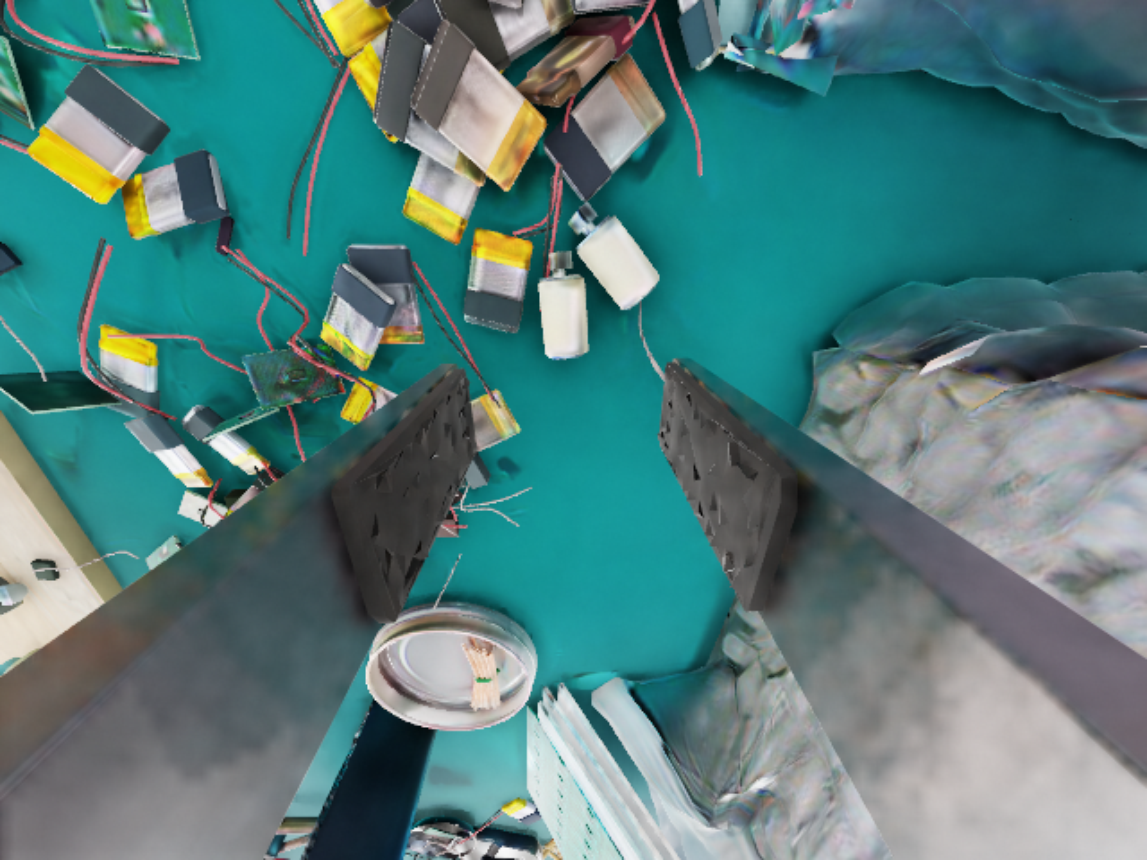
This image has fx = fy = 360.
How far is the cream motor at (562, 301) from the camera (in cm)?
11.2
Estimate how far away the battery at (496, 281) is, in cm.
11.9
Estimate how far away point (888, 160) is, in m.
0.117
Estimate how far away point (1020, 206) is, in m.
0.123
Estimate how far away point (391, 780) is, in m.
0.192
